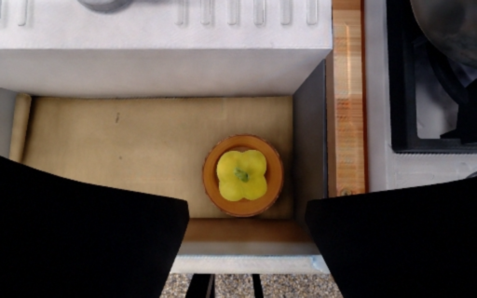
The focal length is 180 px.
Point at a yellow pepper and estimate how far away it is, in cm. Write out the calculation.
Position in the image: (245, 183)
Edges: (241, 152), (243, 197)
Size in pixels = sqrt((243 - 241)**2 + (197 - 152)**2) = 45 px
True size ~ 3.7 cm
Depth = focal length * true size / size in pixels = 180 * 3.7 / 45 = 14.8 cm
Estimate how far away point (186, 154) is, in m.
0.214
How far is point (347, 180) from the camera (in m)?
0.120
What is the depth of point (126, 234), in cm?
4.3
